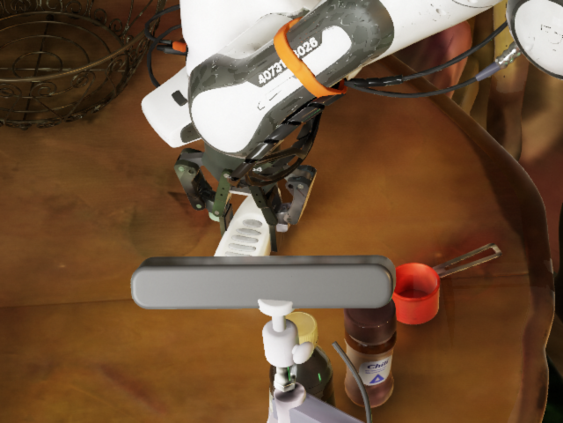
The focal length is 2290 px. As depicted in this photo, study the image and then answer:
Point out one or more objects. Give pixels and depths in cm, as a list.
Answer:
- red measuring cup (420, 294): 224.7 cm
- dark wire basket (83, 69): 235.5 cm

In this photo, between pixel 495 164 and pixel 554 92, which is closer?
pixel 495 164

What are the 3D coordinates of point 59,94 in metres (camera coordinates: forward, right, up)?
(2.506, -0.243, 0.127)

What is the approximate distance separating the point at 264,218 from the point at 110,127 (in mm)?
257

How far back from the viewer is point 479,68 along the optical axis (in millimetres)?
3081

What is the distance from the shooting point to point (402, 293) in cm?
224.9

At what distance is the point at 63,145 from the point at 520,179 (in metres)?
0.48

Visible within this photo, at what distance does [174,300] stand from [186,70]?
2.132 feet

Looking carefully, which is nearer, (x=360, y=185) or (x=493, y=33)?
(x=493, y=33)

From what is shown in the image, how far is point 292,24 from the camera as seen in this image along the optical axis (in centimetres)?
191.7

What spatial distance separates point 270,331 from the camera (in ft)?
5.05

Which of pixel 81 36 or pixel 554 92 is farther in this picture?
pixel 554 92

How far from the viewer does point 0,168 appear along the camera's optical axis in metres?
2.42

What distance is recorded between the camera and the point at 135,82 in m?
2.52

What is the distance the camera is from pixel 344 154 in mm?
2411

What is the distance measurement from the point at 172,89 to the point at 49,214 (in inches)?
10.89

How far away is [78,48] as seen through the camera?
8.412 feet

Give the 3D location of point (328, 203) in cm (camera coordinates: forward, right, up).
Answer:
(235.6, 4.8, 0.9)
